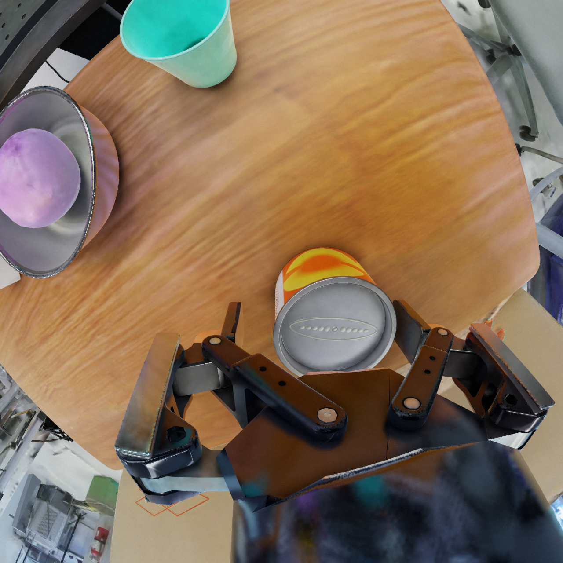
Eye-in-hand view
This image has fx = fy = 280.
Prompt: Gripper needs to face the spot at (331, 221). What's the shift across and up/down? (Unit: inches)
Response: Right 0.5 inches, then up 1.9 inches.

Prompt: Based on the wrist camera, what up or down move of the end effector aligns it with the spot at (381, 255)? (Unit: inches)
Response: Up 1.0 inches.

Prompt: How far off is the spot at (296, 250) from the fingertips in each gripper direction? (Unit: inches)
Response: Left 0.4 inches, then up 1.1 inches, then forward 1.0 inches.

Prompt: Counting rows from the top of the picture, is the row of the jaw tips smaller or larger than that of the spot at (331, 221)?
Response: Larger.

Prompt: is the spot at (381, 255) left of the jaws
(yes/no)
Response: No.

